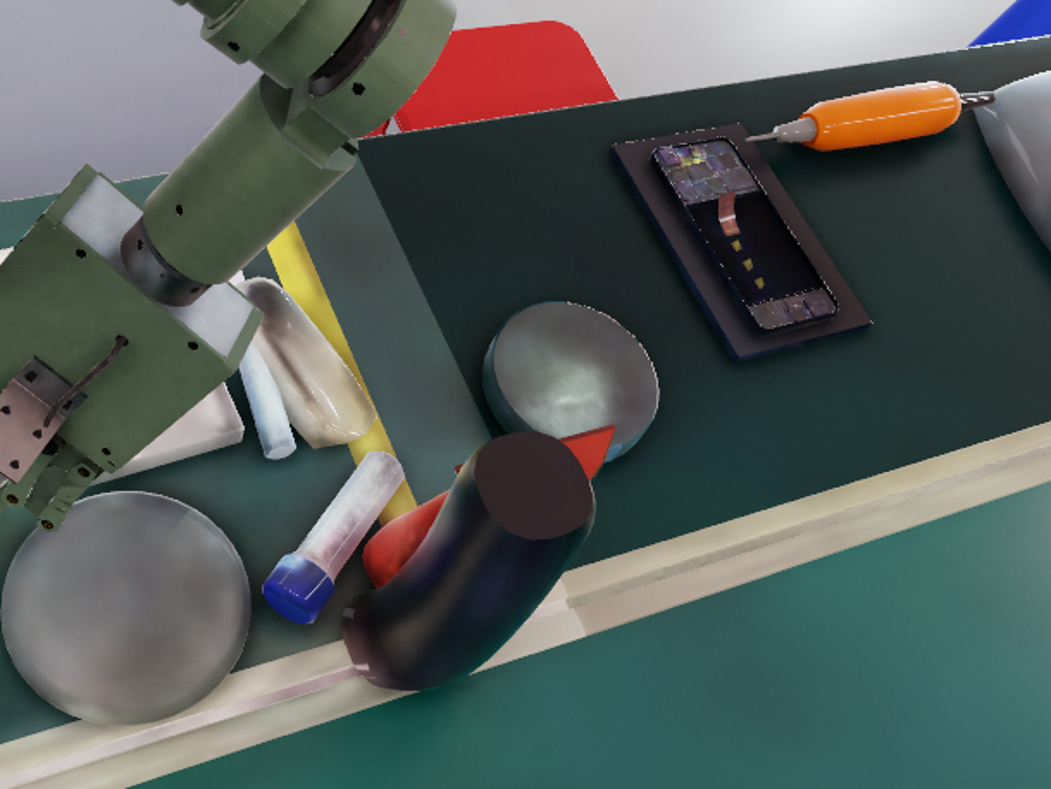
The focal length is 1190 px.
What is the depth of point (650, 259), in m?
0.852
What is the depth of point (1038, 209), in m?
0.951
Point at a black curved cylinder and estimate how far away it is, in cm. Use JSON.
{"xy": [450, 577], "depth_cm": 54.9}
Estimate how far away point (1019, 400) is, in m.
0.860
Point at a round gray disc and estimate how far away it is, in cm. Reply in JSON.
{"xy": [181, 596], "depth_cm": 62.6}
